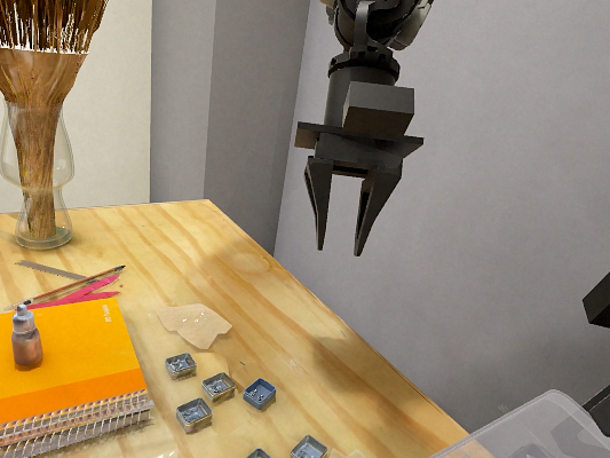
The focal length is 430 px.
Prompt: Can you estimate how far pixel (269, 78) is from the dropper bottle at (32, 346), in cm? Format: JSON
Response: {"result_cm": 192}

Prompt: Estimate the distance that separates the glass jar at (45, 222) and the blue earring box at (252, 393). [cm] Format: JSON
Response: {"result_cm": 37}

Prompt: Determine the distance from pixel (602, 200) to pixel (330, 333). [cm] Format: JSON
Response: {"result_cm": 98}

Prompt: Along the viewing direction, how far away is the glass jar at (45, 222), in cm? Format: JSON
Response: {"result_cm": 54}

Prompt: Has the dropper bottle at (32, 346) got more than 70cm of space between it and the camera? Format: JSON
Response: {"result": false}

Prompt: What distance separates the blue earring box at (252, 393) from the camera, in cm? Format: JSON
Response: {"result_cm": 38}

